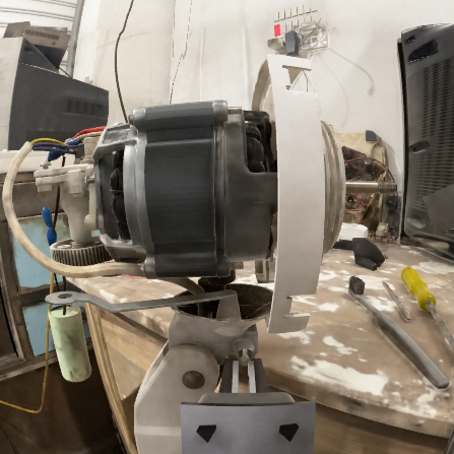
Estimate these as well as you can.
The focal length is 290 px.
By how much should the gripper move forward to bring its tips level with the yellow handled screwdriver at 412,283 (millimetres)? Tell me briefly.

About 155 millimeters along the axis.

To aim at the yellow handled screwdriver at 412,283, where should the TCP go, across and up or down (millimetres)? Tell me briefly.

Shift 209 millimeters right and 2 millimeters up.

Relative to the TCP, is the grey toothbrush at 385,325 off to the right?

Yes

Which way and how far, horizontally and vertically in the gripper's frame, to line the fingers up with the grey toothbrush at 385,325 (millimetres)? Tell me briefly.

Move the gripper 132 millimeters right and 14 millimeters down.

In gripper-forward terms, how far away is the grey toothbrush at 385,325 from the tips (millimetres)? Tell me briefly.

81 millimeters along the approach axis.

